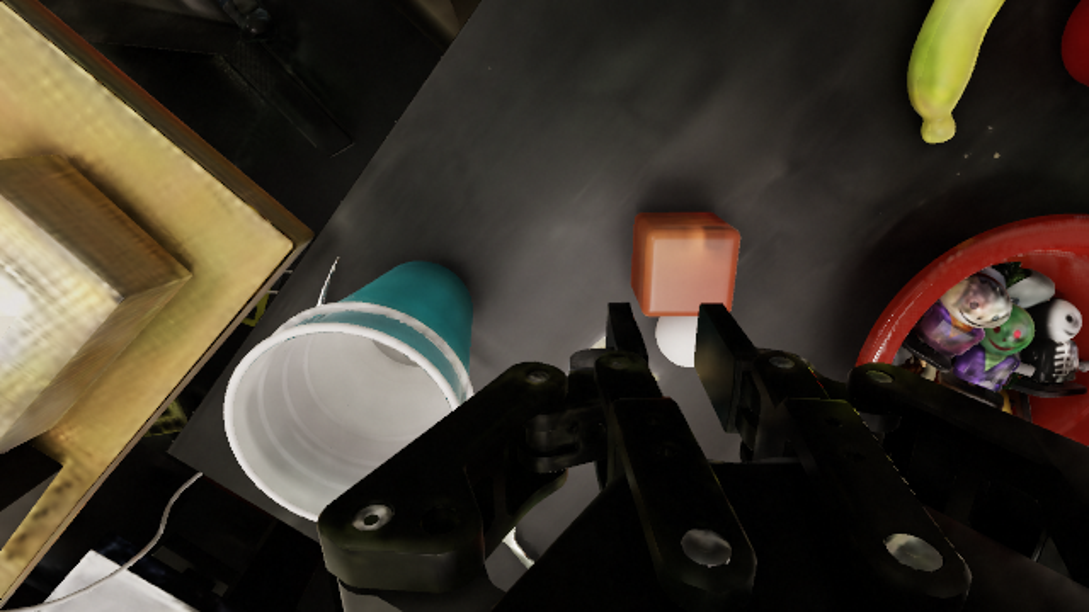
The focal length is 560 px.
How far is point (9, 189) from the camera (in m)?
0.260
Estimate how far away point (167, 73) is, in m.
0.984
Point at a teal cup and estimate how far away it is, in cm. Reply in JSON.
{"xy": [409, 289], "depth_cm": 26.9}
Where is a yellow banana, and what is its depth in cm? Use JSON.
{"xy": [943, 65], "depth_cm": 26.5}
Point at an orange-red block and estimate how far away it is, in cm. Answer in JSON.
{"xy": [698, 274], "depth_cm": 28.2}
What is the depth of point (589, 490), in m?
0.398
